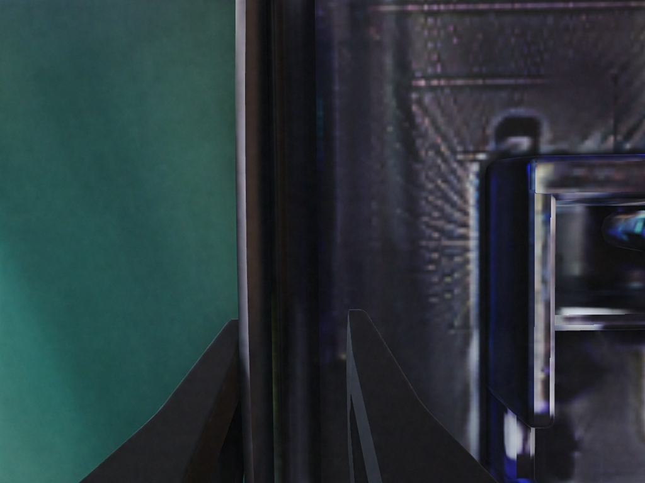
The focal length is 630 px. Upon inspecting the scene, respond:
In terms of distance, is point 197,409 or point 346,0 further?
point 346,0

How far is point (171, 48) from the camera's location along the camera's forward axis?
15.8 centimetres

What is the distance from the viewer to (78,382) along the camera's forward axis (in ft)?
0.532

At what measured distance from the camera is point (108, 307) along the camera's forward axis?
0.161 m

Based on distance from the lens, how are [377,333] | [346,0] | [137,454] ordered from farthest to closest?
[346,0] → [377,333] → [137,454]

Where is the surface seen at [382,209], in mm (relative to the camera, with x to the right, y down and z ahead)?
(15, -8, 155)

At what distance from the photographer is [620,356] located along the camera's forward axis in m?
0.151

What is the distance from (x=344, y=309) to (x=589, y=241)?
0.061 meters

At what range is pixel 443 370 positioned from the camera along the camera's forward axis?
0.157m

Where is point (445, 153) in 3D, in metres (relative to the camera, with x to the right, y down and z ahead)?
(0.030, -0.022, 0.154)

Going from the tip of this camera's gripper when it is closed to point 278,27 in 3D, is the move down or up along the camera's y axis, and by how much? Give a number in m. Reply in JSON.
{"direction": "up", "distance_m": 0.057}

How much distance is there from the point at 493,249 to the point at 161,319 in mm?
85

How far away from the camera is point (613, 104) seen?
0.502 ft

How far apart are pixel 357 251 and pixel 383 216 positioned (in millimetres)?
11

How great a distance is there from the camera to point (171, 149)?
159 mm

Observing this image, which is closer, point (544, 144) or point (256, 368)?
point (256, 368)

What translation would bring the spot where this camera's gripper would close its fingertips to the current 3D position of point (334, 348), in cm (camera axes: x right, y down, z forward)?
(0.8, 0.8, 3.8)

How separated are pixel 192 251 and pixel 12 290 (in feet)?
0.156

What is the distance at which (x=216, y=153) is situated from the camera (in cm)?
15.9

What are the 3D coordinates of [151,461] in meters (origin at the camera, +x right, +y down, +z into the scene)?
(-0.020, 0.026, 0.074)

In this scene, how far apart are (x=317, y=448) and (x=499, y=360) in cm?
5.0

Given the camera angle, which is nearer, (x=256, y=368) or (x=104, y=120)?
(x=256, y=368)

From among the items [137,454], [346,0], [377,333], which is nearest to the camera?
[137,454]

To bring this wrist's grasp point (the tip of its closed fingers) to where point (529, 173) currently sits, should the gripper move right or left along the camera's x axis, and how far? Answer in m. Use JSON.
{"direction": "right", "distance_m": 0.046}

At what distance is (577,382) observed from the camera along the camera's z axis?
15.2cm

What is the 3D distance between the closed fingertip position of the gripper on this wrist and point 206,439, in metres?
0.039

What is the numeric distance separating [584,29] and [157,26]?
0.105 m
